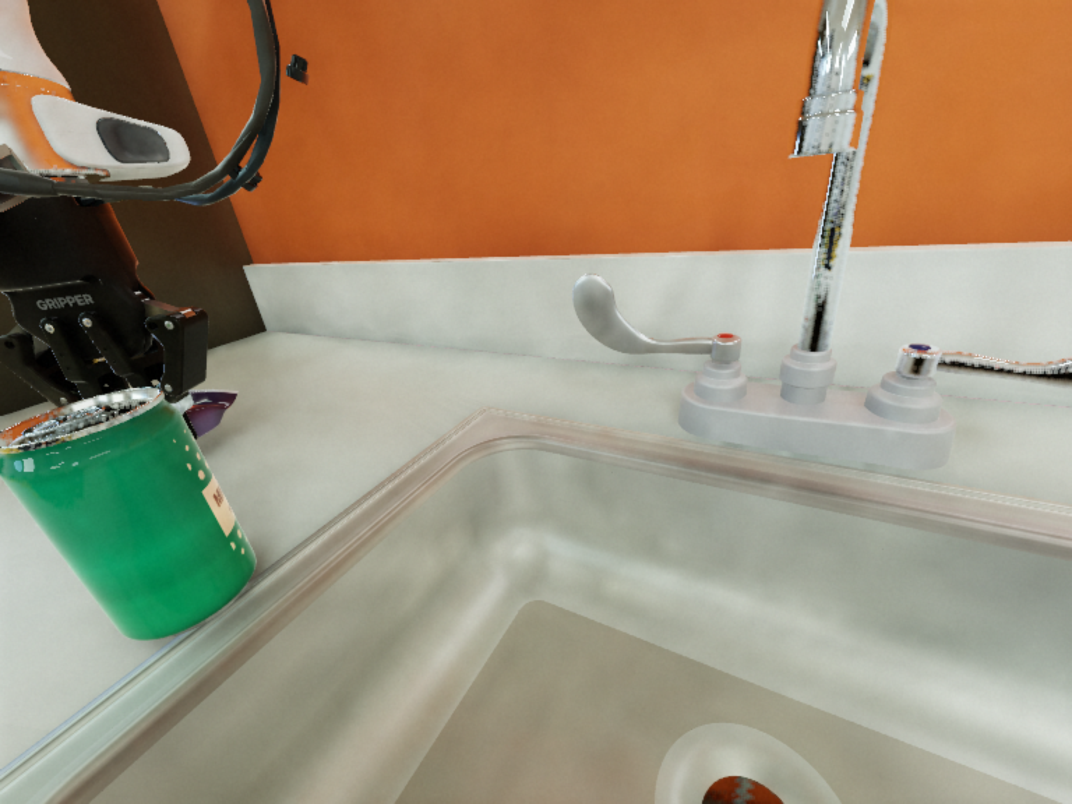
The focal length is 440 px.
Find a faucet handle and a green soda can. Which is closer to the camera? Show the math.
Faucet handle: at (612, 335), depth: about 31.8 cm
Green soda can: at (115, 533), depth: about 17.3 cm
Compare the depths: 17.3 < 31.8
Answer: green soda can
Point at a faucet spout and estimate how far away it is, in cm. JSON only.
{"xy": [835, 73], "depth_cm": 15.5}
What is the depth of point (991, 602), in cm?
22.4
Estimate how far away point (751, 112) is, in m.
0.324
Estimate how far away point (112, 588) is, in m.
0.181
